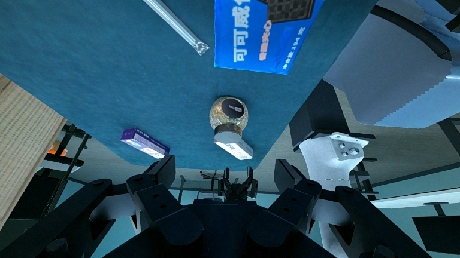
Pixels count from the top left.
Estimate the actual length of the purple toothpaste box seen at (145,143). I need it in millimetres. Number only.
192
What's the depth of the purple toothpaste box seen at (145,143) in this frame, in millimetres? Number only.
600
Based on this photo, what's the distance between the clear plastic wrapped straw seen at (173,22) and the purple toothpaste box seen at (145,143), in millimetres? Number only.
457
